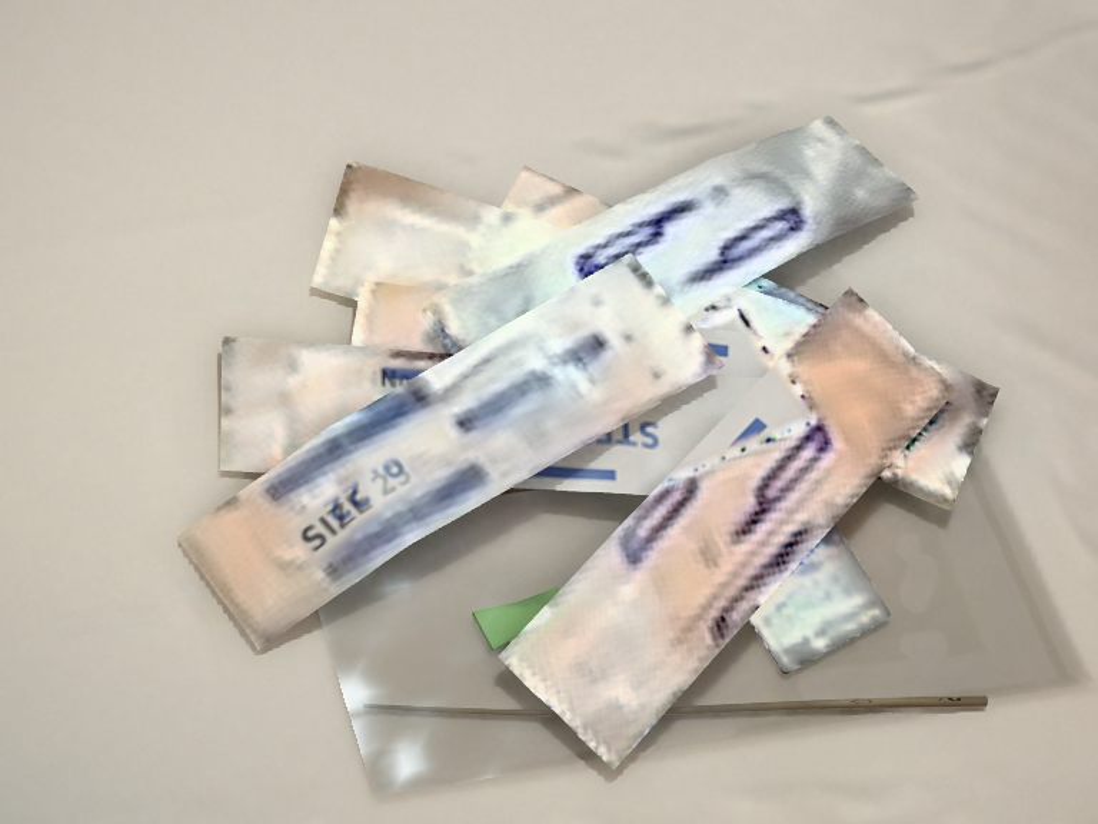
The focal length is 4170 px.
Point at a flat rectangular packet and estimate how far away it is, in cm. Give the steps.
Position in the image: (625, 602)
Edges: (671, 472), (784, 578)
Apparent size = √((784 − 671)² + (578 − 472)²) = 155 px
Actual size ≈ 2.5 cm
Distance = focal length × actual size ÷ apparent size = 4170 × 2.5 ÷ 155 = 67.3 cm
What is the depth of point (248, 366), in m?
0.687
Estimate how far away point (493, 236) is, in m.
0.709
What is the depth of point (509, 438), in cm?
68.2
